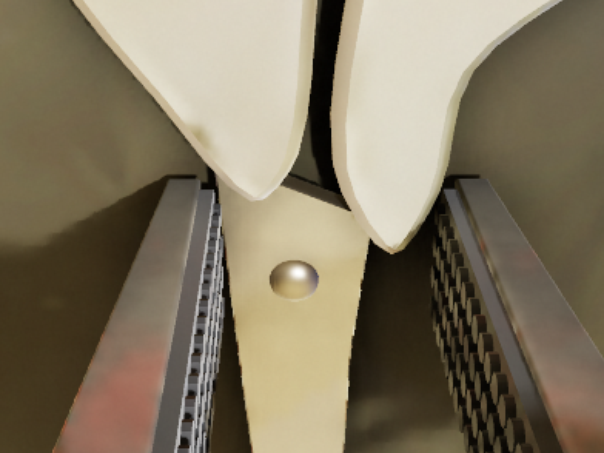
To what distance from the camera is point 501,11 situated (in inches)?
4.87

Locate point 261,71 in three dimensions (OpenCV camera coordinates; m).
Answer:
(-0.005, -0.019, 0.128)

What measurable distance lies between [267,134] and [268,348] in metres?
0.040

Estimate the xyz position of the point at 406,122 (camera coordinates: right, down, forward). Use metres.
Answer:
(0.013, -0.013, 0.132)

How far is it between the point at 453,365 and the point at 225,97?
44mm

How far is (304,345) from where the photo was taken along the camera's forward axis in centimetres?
16.0

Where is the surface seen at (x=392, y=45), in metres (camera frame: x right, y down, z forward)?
(0.011, -0.021, 0.126)

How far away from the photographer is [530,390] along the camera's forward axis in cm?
10.1

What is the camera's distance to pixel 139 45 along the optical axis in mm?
125

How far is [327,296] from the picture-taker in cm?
15.5

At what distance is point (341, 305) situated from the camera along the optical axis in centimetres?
15.6

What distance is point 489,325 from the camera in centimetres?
11.5

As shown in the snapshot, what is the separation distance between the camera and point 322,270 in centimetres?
15.2

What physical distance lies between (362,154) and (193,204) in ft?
0.076

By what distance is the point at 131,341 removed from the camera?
0.107 meters
